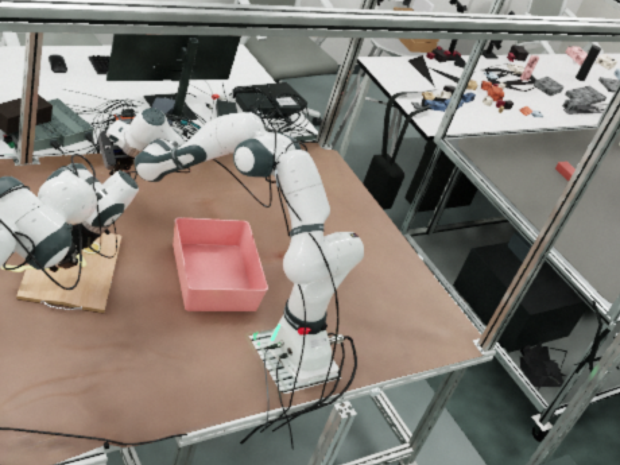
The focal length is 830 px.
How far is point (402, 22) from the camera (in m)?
1.566
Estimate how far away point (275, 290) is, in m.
2.646
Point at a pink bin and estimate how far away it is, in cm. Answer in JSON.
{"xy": [212, 245], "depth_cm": 271.7}
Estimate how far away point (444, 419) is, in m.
3.452
